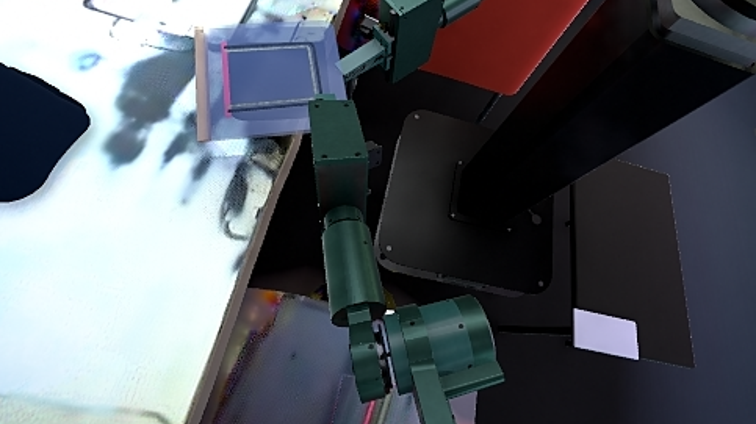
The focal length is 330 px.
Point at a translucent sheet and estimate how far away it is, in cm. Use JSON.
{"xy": [280, 61], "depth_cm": 47.3}
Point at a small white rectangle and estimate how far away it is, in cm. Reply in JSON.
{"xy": [604, 332], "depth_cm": 79.0}
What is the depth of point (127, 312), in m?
0.346
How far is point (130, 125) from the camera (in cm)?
41.2
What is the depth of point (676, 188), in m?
1.613
